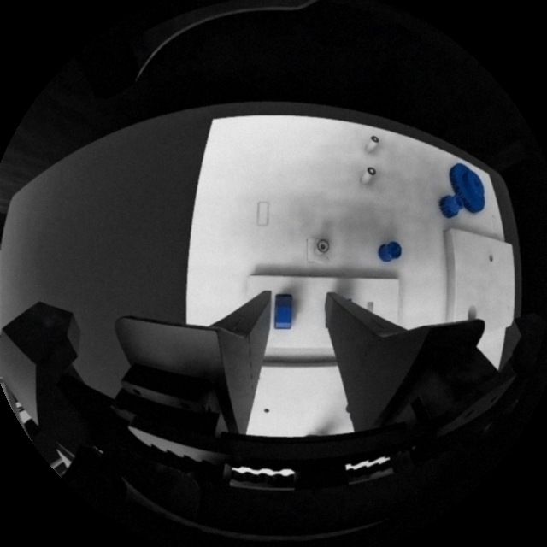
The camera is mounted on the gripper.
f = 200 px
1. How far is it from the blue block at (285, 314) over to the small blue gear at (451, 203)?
18.7 centimeters.
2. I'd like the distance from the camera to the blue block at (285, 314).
12.1 centimeters.
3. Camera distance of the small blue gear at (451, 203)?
13.3 centimeters.
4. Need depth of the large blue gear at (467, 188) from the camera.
13.6 centimeters.
